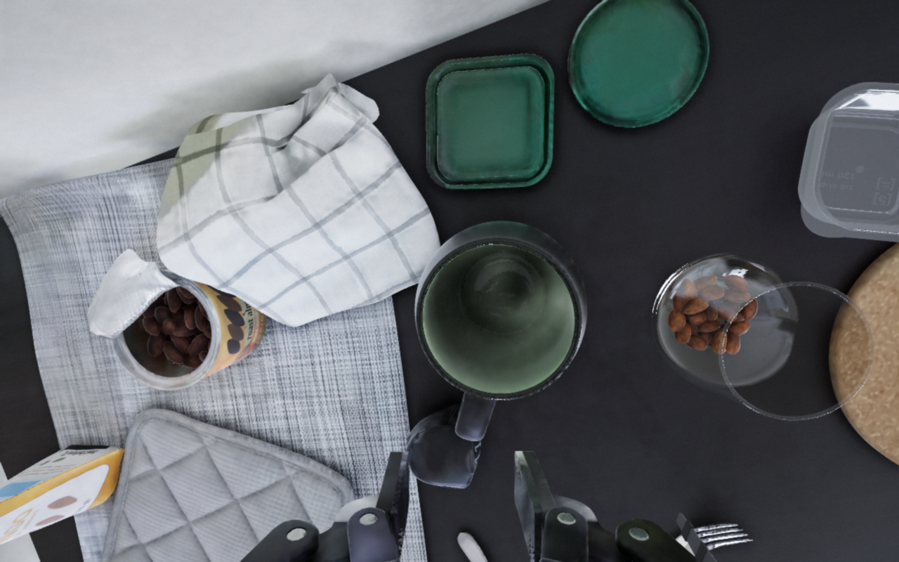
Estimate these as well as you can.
[request] I'm curious how wide the black mug near x=494, y=324 is. Use centimetres.
[reply] 9.2
[request] the clear glass container near x=821, y=331 how wide
Use centimetres.
[reply] 7.3
[request] How wide is the checked white towel from the gripper's point of view, in centimetres?
[reply] 16.8
[request] What distance is the round green lid near x=645, y=40 from the camera at, in centimetres?
[reply] 31.3
[request] Estimate how far from the lens the black mug near x=494, y=324 is. Use centimetres.
[reply] 34.6
